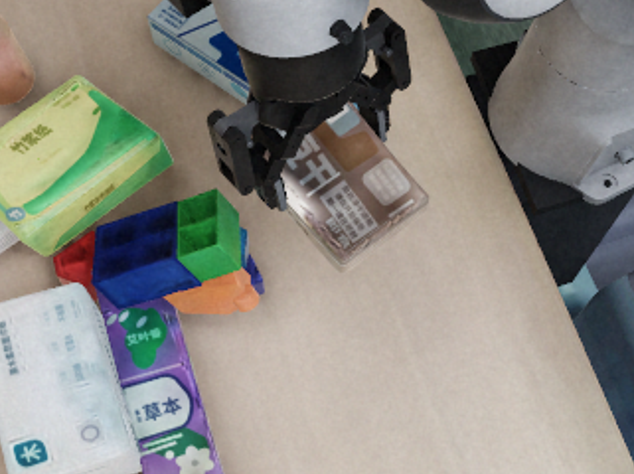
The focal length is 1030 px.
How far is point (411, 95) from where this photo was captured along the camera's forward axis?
3.192ft

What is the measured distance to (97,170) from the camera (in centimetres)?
85.7

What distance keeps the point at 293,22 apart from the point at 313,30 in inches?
0.51

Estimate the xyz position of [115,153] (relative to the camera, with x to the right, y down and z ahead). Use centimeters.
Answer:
(-16.3, -6.8, 86.5)

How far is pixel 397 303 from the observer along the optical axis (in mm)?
896

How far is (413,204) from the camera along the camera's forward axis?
0.70 metres

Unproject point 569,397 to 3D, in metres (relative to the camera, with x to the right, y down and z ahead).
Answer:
(0.218, 0.139, 0.864)

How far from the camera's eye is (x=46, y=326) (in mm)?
805

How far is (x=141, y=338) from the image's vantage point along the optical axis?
0.84 metres

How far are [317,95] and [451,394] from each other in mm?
355

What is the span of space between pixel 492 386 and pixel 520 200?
17.9 centimetres

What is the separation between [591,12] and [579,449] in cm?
36.0

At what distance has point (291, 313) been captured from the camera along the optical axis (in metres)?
0.89

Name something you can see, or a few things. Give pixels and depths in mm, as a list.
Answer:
- brown drink bottle (0, 58): 897 mm
- purple toothpaste box (160, 417): 817 mm
- white tissue pack (18, 358): 796 mm

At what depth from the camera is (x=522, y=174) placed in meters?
0.93
